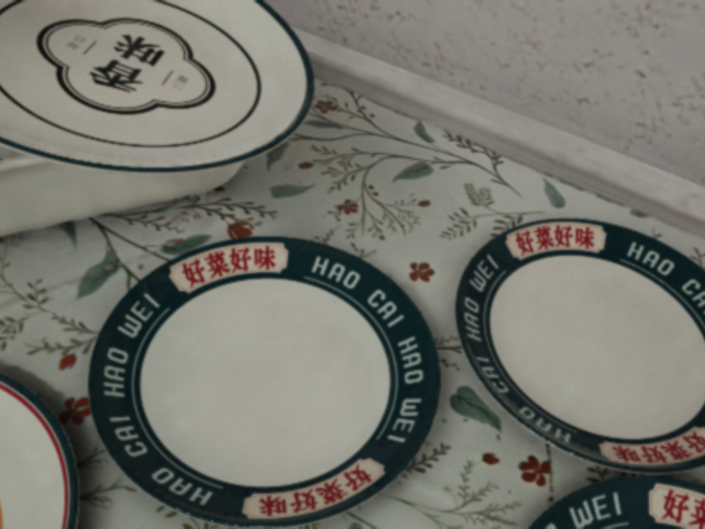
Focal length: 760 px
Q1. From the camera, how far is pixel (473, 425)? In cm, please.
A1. approximately 40.6 cm

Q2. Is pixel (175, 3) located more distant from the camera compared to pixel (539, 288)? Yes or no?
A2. no

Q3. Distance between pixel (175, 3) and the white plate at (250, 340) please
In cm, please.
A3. approximately 17.9 cm

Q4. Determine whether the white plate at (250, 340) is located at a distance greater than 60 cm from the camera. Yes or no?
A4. no

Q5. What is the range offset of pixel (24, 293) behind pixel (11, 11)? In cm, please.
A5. approximately 9.6 cm

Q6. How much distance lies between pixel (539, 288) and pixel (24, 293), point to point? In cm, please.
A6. approximately 30.2 cm

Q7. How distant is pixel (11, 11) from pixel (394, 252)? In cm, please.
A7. approximately 25.1 cm

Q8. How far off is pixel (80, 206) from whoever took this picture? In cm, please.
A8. approximately 45.5 cm

